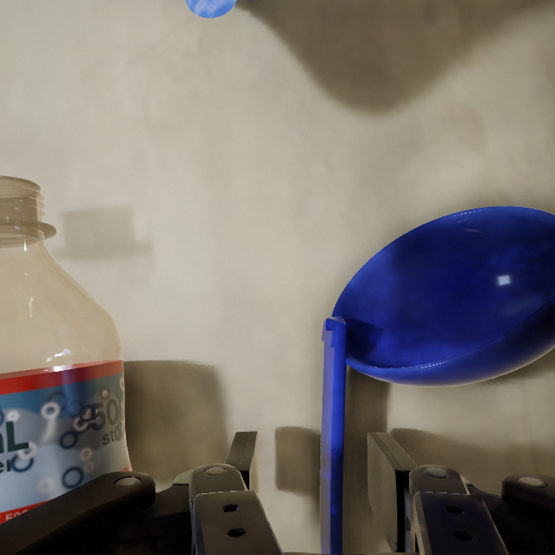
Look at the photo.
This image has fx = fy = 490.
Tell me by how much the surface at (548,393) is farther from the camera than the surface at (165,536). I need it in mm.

60

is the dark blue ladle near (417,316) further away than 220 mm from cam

no

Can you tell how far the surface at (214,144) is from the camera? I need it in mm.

176

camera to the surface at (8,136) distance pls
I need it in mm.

183

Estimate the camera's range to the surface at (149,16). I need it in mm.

181

